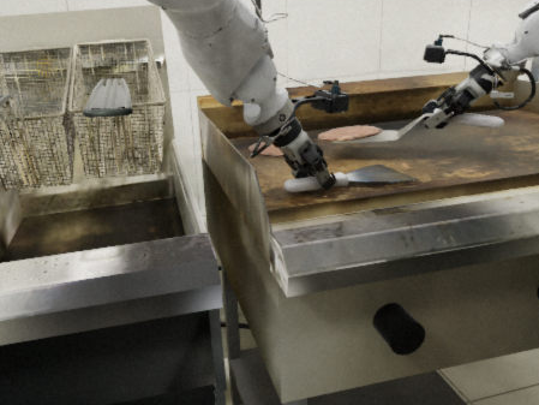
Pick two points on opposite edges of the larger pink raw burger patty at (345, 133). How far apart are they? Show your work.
Physical span ≈ 13.5 cm
Edge pixels: (318, 137), (381, 129)
Span in the image = √((381 − 318)² + (137 − 129)²) = 64 px
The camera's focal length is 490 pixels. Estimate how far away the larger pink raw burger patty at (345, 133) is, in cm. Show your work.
Distance = focal length × physical span / span in the image = 490 × 13.5 / 64 = 103.4 cm
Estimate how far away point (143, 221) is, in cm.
108.7
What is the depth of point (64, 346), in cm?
64.5
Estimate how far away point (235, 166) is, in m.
0.86
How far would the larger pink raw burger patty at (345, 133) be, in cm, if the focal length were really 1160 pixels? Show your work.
Distance = focal length × physical span / span in the image = 1160 × 13.5 / 64 = 244.7 cm
